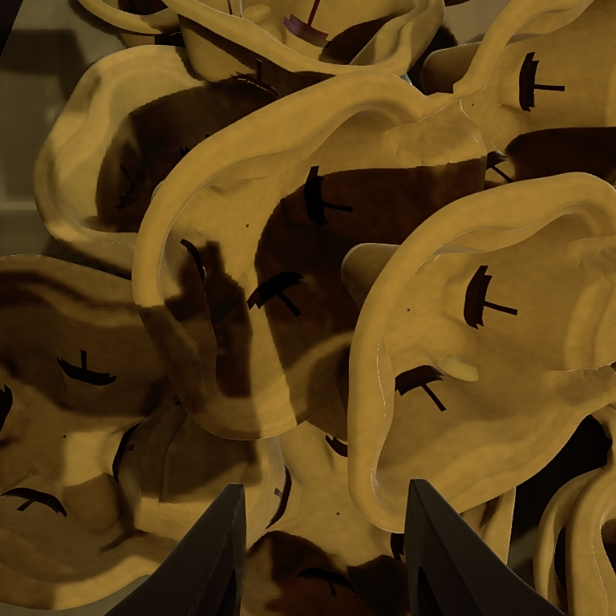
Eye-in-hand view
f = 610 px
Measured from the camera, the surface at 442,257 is 0.210 metres away.
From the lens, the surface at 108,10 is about 0.264 metres away.
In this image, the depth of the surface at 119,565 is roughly 0.186 metres.
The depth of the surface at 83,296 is 0.216 metres.
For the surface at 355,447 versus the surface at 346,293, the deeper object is the surface at 346,293.
